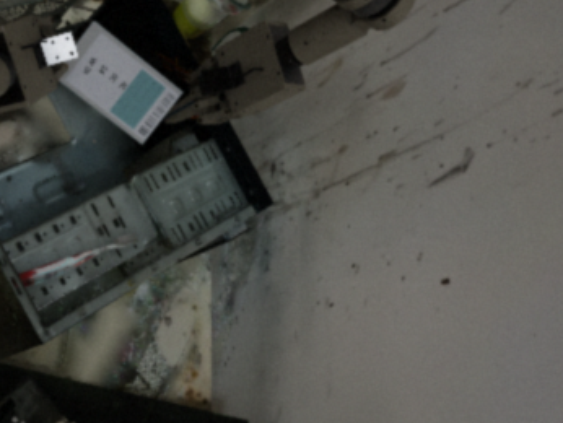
pixel (95, 52) range from camera ... 87.6 cm.
pixel (75, 26) range from camera ... 115.4 cm.
direct distance pixel (231, 61)–the yellow green drink cup at (197, 5) ... 42.0 cm.
Distance (pixel (213, 205), pixel (104, 244)) ... 17.3 cm.
closest to lens, pixel (88, 251) or the yellow green drink cup at (197, 5) ... Pixel (88, 251).
